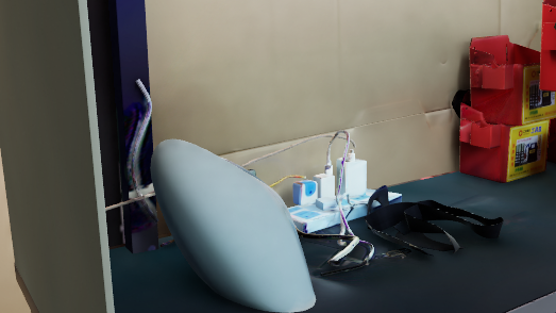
(1) Compute the depth of the point at (393, 135) in camera coordinates. In millimeters, please.
Solution: 1167
(2) Is the black strap at pixel (421, 216) more than 2000 mm from where the picture was taken? Answer yes or no.
Solution: no
(3) whether the smooth gray curved shell at pixel (216, 226) is farther from the viewer than the point at (495, 85)
Answer yes or no.
Solution: no
(4) Estimate depth: the red tool caddy at pixel (499, 97). In millimeters, please.
Solution: 1151
(5) Could you estimate how far the point at (386, 36) is from the camera? In millimeters, please.
Solution: 1107
(6) Taking 1500 mm as the threshold, is the point at (120, 309) beyond it from the camera? Answer yes or no.
Solution: no
